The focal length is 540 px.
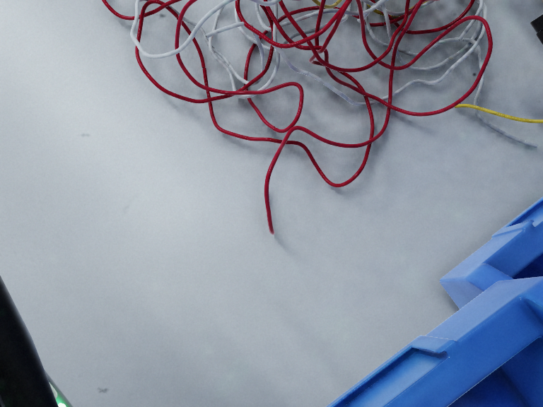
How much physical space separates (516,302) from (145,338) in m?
0.20

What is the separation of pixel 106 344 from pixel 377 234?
0.529ft

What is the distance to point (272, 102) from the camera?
0.32m

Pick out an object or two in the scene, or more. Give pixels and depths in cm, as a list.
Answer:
- white cable (278,51): 27.7 cm
- red cable (266,195): 26.5 cm
- yellow cable (524,119): 29.0 cm

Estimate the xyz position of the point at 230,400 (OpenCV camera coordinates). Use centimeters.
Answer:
(-2.2, 10.6, 29.2)

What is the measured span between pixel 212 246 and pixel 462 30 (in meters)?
0.20

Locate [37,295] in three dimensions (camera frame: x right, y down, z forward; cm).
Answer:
(-12.9, 5.1, 29.9)

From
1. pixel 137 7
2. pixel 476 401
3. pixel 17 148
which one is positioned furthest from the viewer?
pixel 17 148

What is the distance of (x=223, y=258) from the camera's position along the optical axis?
303mm

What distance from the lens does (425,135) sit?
316 mm

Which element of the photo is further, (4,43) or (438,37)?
(4,43)

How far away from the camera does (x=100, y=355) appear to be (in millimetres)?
294

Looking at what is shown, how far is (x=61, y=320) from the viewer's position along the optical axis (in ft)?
0.97

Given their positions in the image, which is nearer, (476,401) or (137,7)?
(476,401)

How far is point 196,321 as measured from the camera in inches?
11.73

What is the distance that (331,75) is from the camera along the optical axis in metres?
0.29

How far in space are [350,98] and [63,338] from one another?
0.21m

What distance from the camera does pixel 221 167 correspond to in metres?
0.31
